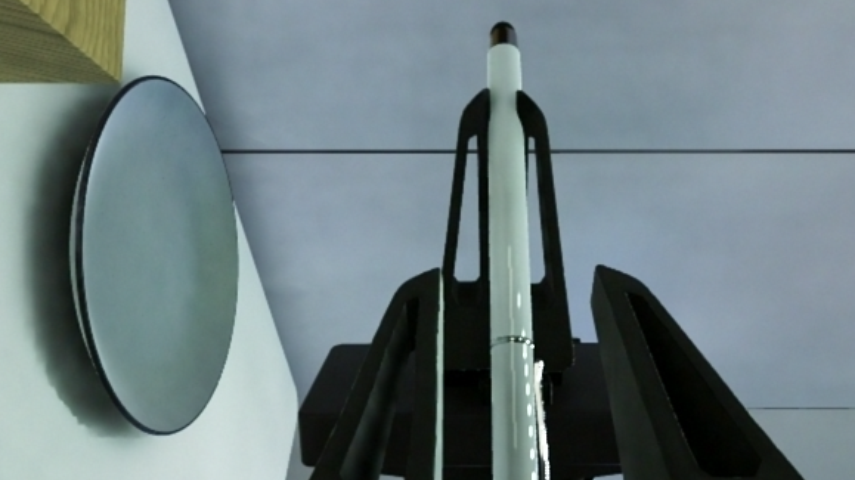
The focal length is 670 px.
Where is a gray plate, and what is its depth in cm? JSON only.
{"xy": [163, 226], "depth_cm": 44.8}
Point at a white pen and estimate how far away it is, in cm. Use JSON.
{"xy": [510, 253], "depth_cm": 15.0}
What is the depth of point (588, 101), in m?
0.535
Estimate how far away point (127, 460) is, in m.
0.410
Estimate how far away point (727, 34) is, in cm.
49.6
